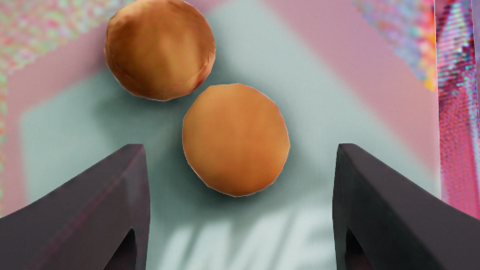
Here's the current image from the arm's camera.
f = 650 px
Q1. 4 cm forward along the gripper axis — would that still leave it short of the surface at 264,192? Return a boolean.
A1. false

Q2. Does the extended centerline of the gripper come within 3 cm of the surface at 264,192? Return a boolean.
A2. true

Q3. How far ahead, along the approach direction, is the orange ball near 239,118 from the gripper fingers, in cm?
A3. 1.7

